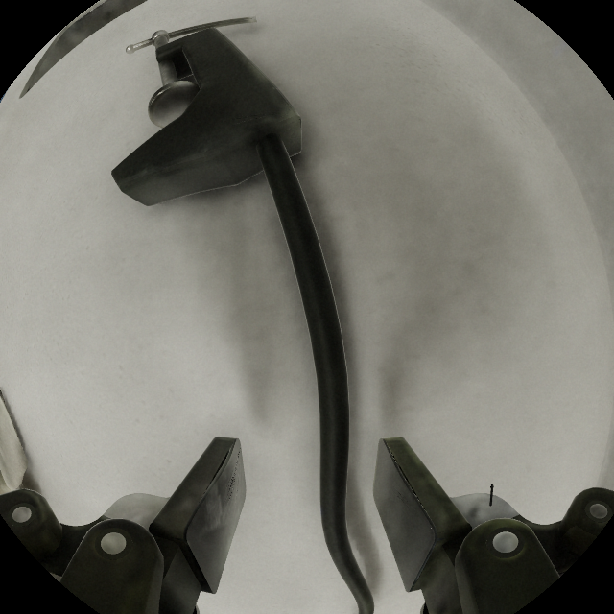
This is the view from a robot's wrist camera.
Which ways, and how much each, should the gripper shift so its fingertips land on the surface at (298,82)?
left 4 millimeters, then up 145 millimeters, then forward 19 millimeters
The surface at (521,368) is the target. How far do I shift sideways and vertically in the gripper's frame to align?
right 90 millimeters, then up 19 millimeters
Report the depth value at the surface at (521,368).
around 79 millimeters
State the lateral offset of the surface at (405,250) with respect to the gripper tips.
right 33 millimeters
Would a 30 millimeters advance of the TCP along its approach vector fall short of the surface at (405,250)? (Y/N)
N
